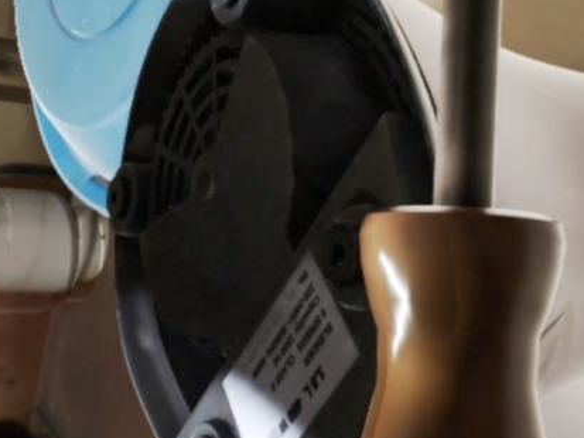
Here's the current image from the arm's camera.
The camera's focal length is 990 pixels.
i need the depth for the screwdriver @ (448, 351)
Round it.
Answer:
11 cm.
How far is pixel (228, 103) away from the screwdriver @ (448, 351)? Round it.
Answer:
20 cm.
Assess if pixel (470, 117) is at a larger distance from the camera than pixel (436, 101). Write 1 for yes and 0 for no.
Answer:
0
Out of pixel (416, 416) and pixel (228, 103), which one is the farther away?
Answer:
Pixel (228, 103).
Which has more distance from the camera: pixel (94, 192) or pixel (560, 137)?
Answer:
Pixel (94, 192).
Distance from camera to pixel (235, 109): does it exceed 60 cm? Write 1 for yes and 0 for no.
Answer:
0
